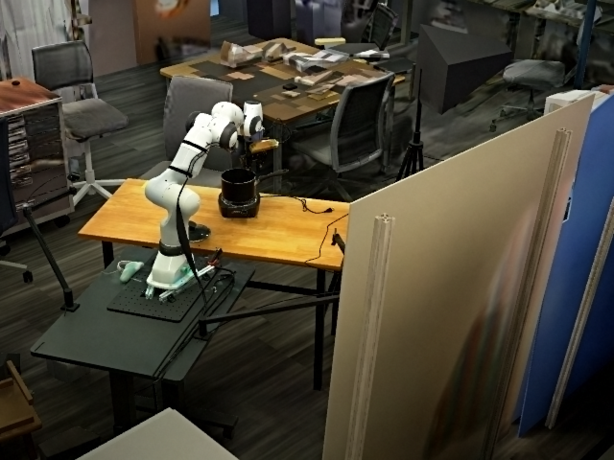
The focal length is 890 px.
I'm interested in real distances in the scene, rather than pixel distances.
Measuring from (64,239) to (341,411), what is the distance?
3.23 meters

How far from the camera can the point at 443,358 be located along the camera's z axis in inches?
119.45

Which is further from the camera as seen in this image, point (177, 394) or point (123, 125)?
point (123, 125)

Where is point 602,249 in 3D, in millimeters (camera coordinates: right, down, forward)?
(1136, 76, 3427)

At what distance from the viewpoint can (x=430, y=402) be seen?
3105 millimetres

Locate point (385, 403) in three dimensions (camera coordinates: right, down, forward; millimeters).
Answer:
(251, 560, 2859)

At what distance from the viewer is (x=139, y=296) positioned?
3543 mm

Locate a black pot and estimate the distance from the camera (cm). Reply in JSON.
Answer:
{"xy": [234, 181], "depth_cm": 424.5}

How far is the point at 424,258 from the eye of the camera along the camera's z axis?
2.64 metres

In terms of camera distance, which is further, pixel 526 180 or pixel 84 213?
pixel 84 213

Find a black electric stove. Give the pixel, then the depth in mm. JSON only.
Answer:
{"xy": [230, 207], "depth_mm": 4127}

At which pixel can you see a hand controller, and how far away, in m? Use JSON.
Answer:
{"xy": [126, 276], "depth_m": 3.641}

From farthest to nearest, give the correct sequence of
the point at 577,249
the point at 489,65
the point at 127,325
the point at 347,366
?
the point at 489,65
the point at 577,249
the point at 127,325
the point at 347,366

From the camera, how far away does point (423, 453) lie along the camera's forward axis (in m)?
3.25

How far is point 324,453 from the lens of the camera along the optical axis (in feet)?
8.88

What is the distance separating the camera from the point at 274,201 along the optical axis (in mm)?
4330

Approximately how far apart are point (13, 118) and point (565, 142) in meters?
3.26

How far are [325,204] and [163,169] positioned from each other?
1.41 m

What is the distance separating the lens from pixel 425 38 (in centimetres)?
407.6

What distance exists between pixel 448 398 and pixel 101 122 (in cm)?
311.3
